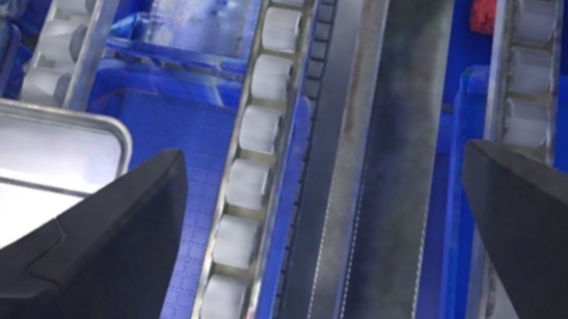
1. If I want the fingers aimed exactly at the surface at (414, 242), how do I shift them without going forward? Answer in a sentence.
Go 2.7 inches to the right and 5.4 inches down.
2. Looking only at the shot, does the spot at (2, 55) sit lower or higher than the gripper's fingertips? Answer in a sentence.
The spot at (2, 55) is higher in the shot.
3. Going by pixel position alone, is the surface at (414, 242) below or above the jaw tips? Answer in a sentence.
The surface at (414, 242) appears below the jaw tips in the 2D image.
